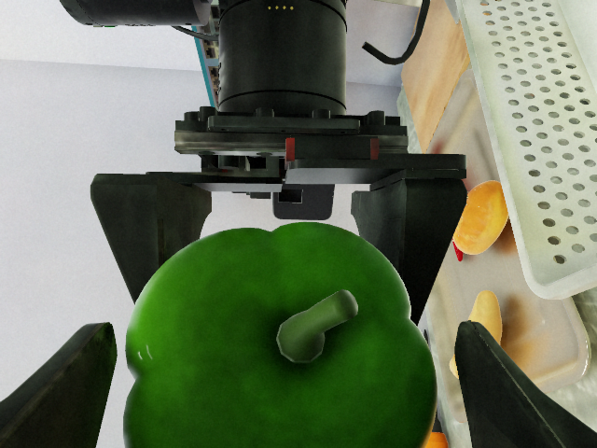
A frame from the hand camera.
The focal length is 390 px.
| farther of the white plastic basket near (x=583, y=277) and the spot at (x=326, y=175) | the white plastic basket near (x=583, y=277) |
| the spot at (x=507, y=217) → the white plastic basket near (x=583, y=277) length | 196 millimetres |
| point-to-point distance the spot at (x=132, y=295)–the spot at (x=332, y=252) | 65 millimetres |
